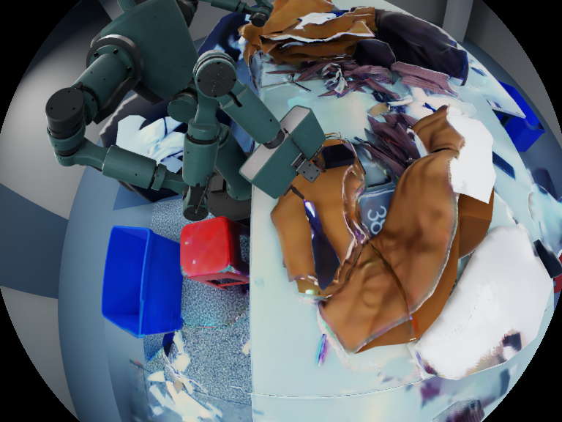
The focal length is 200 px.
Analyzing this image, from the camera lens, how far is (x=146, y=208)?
165.3 cm

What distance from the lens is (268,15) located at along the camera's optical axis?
0.543 m

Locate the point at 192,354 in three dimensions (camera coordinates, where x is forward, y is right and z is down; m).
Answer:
(1.089, -0.641, 1.037)

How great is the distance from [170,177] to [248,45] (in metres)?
1.078

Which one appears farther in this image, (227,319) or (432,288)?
(227,319)

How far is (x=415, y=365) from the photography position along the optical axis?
32.5cm

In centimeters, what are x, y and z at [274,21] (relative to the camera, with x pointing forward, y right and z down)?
(66.0, -3.0, -90.7)

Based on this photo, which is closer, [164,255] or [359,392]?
[359,392]

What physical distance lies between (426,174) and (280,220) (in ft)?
1.187

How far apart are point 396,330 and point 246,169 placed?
0.453 meters

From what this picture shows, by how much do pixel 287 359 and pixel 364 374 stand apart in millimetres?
201

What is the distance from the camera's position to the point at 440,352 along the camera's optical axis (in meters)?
0.278

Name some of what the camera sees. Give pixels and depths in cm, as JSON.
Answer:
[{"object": "red plastic stool", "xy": [209, 253], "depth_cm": 81.9}, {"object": "blue plastic crate", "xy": [151, 260], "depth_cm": 102.7}]

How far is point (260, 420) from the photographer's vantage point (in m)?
0.338

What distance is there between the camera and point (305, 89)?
72.9cm

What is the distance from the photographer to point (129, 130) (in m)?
1.341

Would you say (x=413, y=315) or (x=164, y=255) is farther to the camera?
(x=164, y=255)

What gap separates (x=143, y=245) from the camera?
4.724 feet
